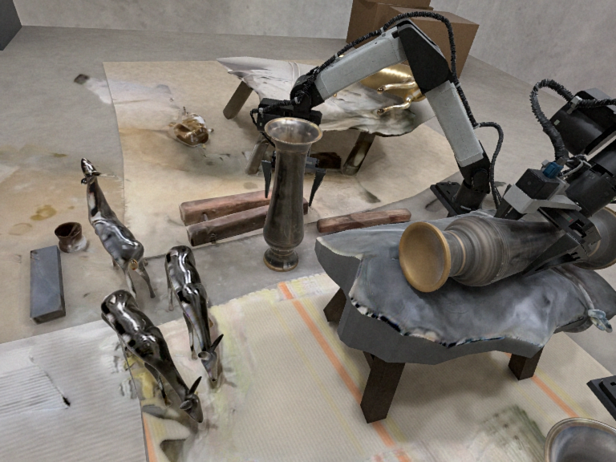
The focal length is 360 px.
> What distance is the small cup at (66, 233) from the camera at? (Unit: millimeters) Digits only.
835
> Tell me the distance from the camera to the tall dark vase at (485, 243). (Unit: millimeters) Digits only.
440
> Find which of the black metal deer figurine at (131, 326) and the spot at pixel (433, 202) lies farther from the camera.
spot at pixel (433, 202)
> need distance the dark metal vase at (288, 151) to the spot at pixel (433, 202)
(Unit: millimeters) Digits only.
666
> i need the depth for the spot at pixel (492, 280)
(Unit: millimeters) Digits only.
455
